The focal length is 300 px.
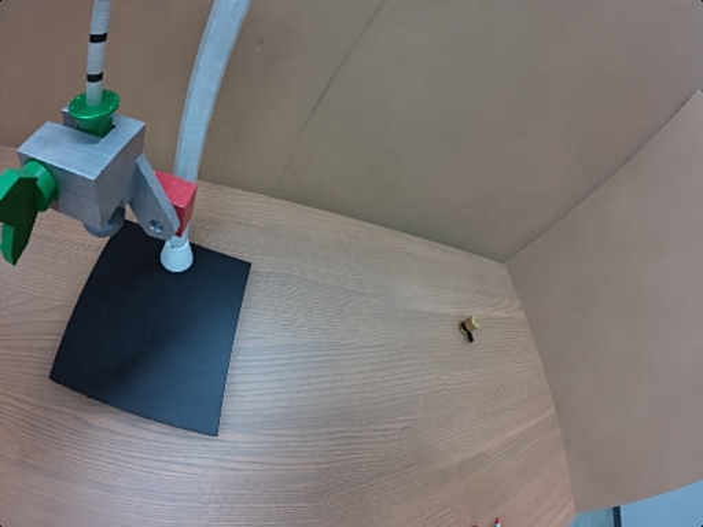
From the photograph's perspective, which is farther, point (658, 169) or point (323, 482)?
point (658, 169)

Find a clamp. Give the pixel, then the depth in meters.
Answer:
(85, 187), 0.068 meters

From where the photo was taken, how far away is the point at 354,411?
0.37 m

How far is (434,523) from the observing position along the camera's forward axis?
12.25 inches

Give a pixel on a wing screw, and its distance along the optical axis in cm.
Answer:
(37, 183), 5.6 cm

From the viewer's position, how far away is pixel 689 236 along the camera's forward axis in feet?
1.16

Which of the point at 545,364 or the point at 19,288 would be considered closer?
the point at 19,288

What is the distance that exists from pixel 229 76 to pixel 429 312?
1.652ft

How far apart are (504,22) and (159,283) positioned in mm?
561

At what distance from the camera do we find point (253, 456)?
275mm

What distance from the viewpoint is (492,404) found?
0.50 metres

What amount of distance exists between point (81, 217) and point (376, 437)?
0.40 metres

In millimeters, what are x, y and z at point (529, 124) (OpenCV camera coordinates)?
(313, -245, 429)

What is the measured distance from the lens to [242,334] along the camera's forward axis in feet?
1.15

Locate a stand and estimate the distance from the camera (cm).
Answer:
(183, 312), 31.2 cm

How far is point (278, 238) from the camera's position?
463mm

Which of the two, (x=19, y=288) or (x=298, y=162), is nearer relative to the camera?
(x=19, y=288)

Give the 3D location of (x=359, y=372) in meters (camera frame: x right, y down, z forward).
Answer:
(0.011, 0.153, 0.404)

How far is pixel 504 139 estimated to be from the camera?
1.498 ft

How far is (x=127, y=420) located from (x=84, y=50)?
0.46 metres
